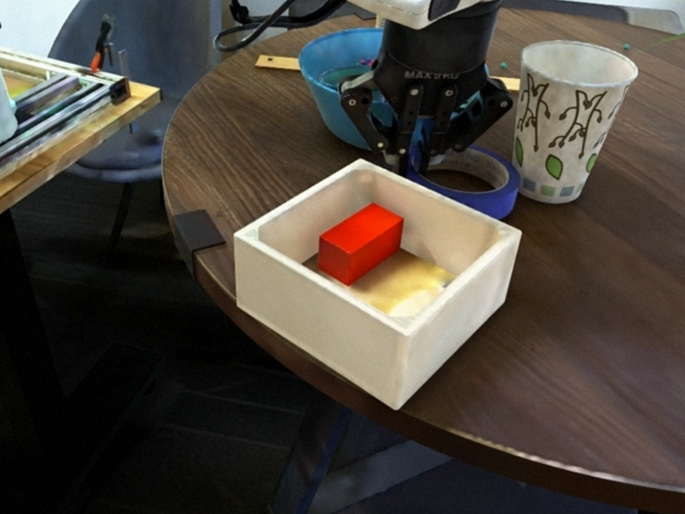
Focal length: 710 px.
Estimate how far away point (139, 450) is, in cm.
161.7
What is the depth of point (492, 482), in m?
0.861
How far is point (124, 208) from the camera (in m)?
2.063
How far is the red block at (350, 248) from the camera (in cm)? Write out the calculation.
Actual size ~ 6.8 cm
Edge pixels: (321, 270), (397, 215)
Size in pixels = sqrt((397 - 321)**2 + (270 - 215)**2) = 94 px
Depth = focal length * actual size / size in pixels = 710 * 6.8 / 94 = 51.4 cm
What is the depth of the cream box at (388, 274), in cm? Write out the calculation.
Actual size ~ 14.8 cm
Edge pixels: (281, 204), (474, 331)
Size in pixels = sqrt((474 - 281)**2 + (331 - 204)**2) = 231 px
Depth = focal length * actual size / size in pixels = 710 * 14.8 / 231 = 45.5 cm
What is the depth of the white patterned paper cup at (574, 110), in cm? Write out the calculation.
Actual size ~ 13.1 cm
Edge pixels: (568, 202), (580, 42)
Size in pixels = sqrt((580 - 568)**2 + (202 - 42)**2) = 160 px
Depth = focal length * actual size / size in pixels = 710 * 13.1 / 160 = 58.1 cm
